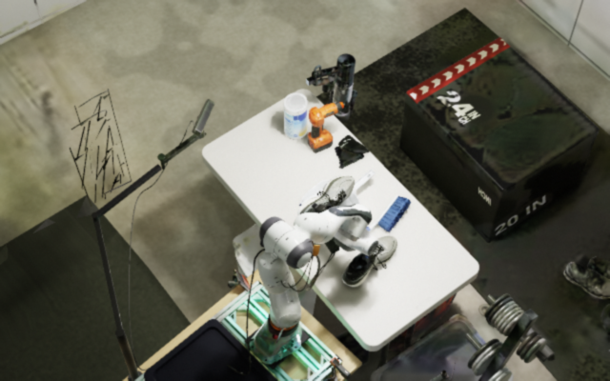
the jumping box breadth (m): 0.91
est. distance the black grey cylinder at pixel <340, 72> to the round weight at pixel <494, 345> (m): 1.35
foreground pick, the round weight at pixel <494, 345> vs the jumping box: round weight
